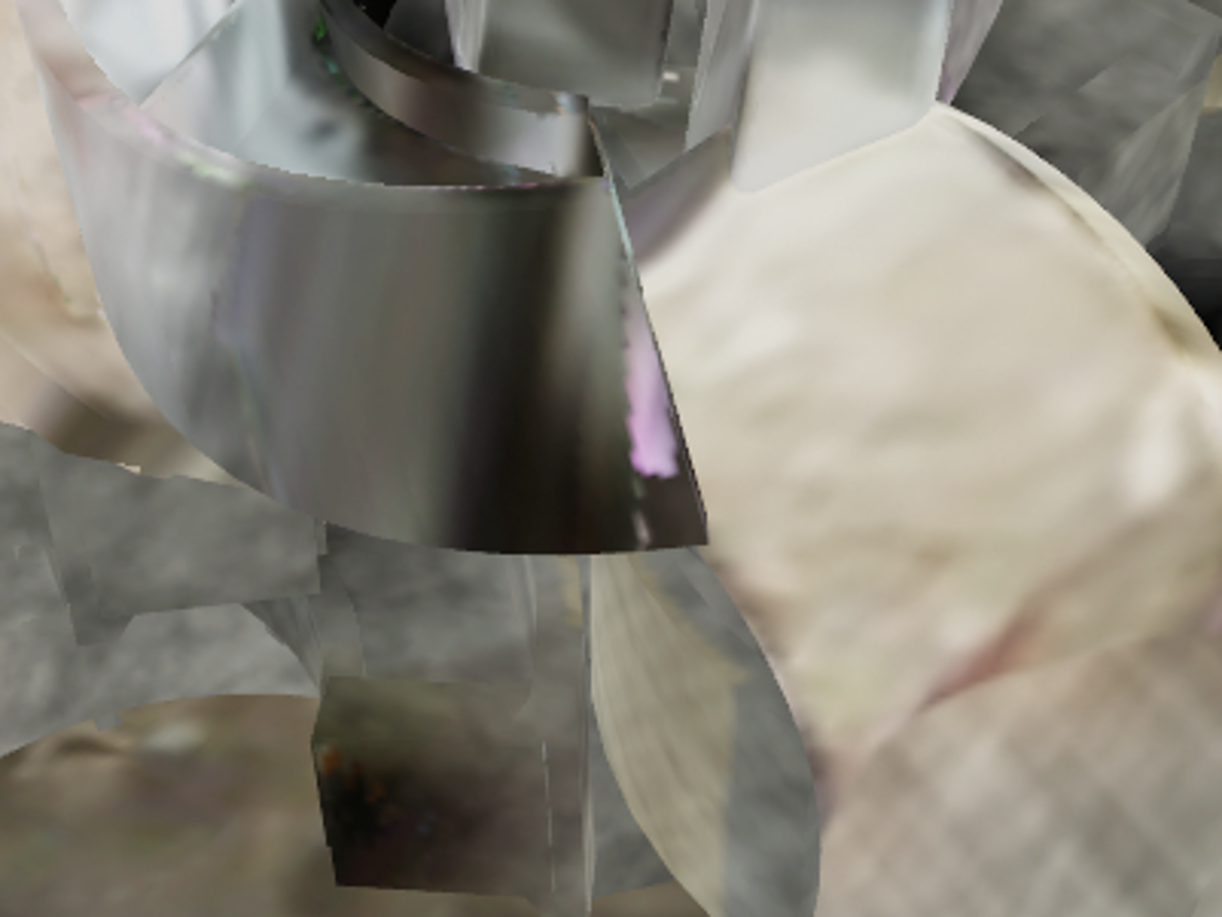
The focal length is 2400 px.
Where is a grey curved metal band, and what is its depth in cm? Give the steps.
Location: (245, 251)
Endpoints: (95, 283), (599, 139)
Size in the image = √((599 - 95)² + (283 - 139)²) = 524 px
Real size ≈ 4.2 cm
Distance from the camera = focal length · real size / size in the image = 2400 · 4.2 / 524 = 19.2 cm
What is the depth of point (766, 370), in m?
0.184
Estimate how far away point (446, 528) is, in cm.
17.6
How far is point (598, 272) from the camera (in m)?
0.173
